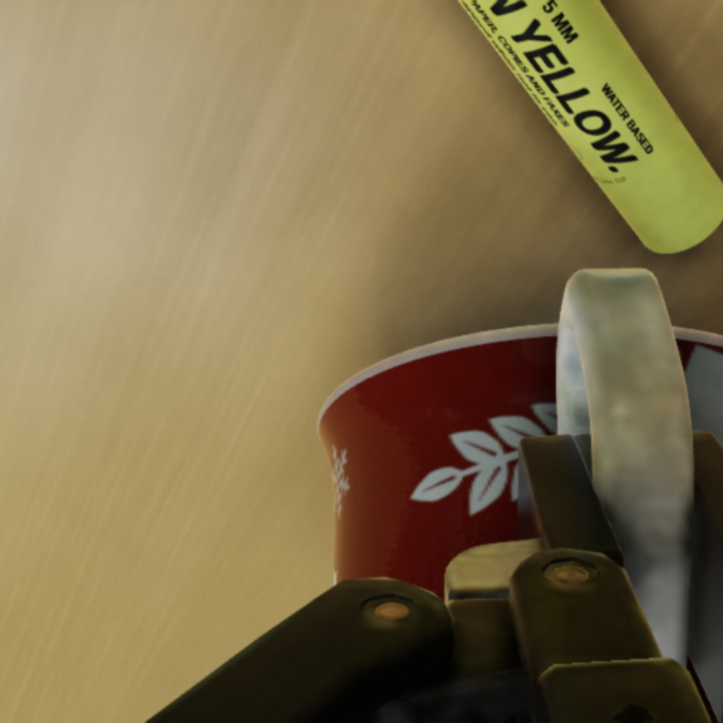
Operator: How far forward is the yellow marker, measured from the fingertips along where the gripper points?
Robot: 4.3 centimeters
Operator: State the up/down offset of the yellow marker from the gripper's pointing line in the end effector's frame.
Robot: 5.7 centimeters up
